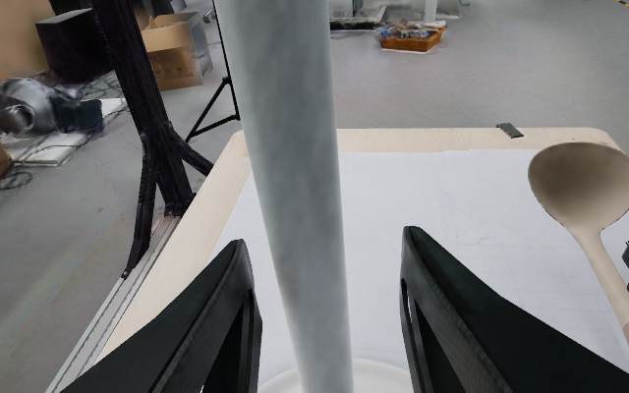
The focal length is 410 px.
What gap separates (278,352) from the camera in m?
0.35

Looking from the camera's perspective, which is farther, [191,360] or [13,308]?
[13,308]

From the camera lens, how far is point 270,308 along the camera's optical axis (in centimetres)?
38.9

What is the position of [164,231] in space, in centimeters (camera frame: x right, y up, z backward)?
(-52.6, -12.2, -143.7)

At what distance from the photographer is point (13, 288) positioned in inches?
52.18

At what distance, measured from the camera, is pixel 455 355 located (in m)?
0.06

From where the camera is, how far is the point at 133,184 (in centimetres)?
176.5

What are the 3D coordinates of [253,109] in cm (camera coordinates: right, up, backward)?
(-1.1, 1.6, -7.3)

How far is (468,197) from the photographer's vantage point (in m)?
0.50

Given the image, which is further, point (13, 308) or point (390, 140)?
point (13, 308)

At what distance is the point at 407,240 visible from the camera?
90 millimetres

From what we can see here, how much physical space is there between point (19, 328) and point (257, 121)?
4.796 ft

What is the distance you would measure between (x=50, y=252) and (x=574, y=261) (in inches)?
62.56

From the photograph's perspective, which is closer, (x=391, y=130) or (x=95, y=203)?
(x=391, y=130)

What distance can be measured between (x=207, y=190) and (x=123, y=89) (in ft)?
2.87

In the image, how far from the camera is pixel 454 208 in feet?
1.59

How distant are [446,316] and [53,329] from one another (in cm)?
140.9

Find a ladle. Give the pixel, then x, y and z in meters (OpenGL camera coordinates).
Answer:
[600, 181], at (0.255, 0.014, -0.366)
